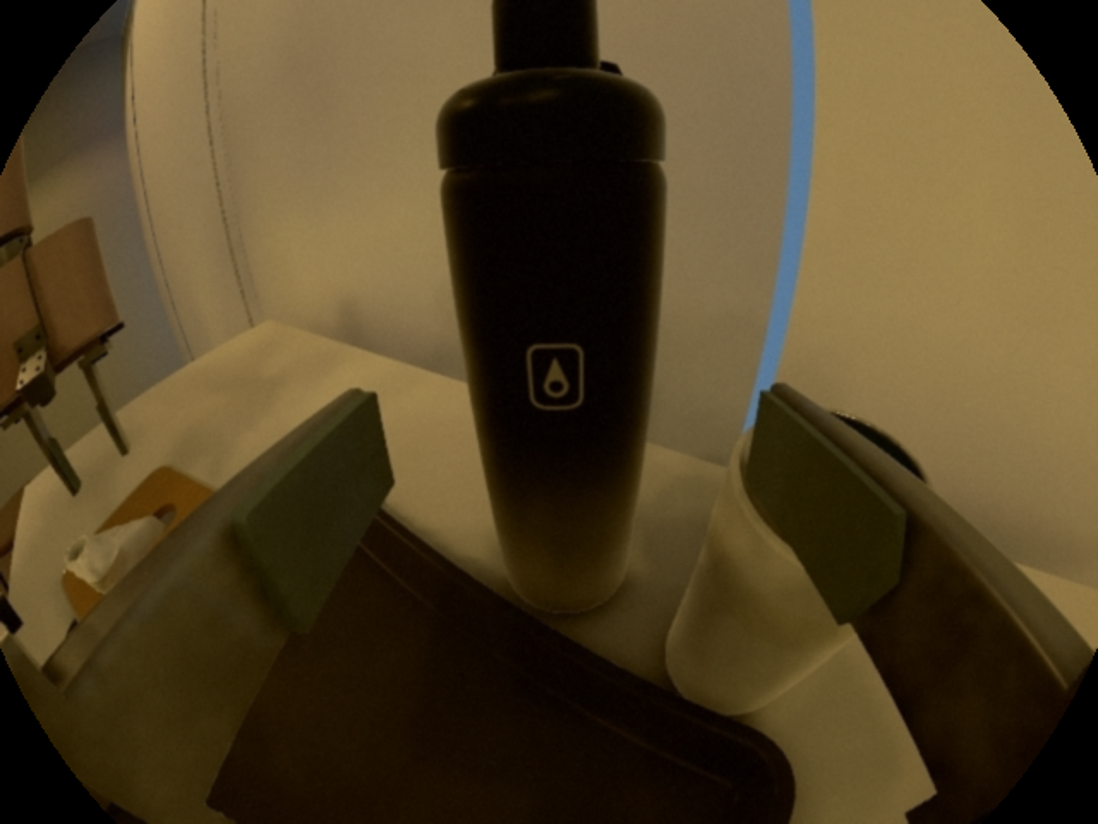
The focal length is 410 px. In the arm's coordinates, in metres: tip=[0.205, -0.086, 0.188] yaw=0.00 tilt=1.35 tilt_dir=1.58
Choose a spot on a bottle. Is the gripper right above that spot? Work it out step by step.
Bottle: pixel (553, 488)
Where the gripper would land: (570, 681)
Error right in the image ≈ -0.006 m
Error up in the image ≈ 0.042 m
Image right, in the arm's axes = (cos(yaw), sin(yaw)) = (cos(0.00), sin(0.00)) = (1.000, 0.000)
Image up, in the arm's axes = (-sin(yaw), cos(yaw)) = (0.000, 1.000)
Move = error right * image right + error up * image up = -0.006 * (1.000, 0.000) + 0.042 * (0.000, 1.000) = (-0.006, 0.042) m
Target = tip + move = (0.205, -0.086) + (-0.006, 0.042) = (0.199, -0.044) m
Distance to move = sqrt((-0.006)^2 + 0.042^2) = 0.042 m
Lined up (within 0.02 m)? 0.042 >= 0.02, so no
